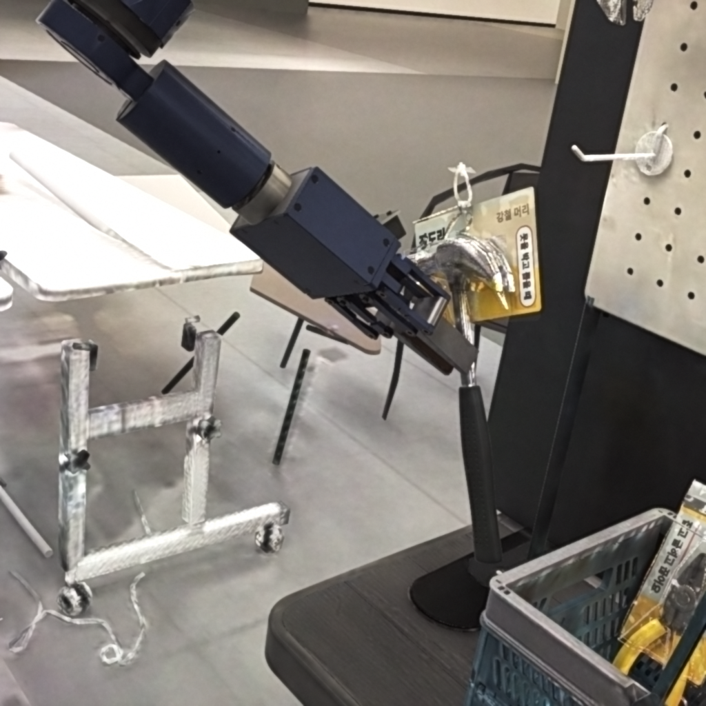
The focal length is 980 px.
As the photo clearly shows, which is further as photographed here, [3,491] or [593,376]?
[3,491]

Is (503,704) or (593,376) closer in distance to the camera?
(503,704)

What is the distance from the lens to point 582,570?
0.698 meters

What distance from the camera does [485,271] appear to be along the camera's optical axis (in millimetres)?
698

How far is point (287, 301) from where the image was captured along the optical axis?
2640mm

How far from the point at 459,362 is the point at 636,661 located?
29.3 cm

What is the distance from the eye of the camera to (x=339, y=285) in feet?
2.192

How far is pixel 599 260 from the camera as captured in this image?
0.812m

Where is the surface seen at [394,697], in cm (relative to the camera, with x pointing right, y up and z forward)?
(3.2, -26.2, 74.8)

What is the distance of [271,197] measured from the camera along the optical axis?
62.9cm

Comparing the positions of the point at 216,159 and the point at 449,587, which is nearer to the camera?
the point at 216,159

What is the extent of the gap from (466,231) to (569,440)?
0.800ft

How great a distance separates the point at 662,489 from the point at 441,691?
10.44 inches

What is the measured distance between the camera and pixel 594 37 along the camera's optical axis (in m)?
0.837

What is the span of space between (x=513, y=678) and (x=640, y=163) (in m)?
0.398

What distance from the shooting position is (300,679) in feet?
2.548

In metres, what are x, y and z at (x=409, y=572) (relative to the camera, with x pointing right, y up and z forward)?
(0.052, -0.202, 0.902)

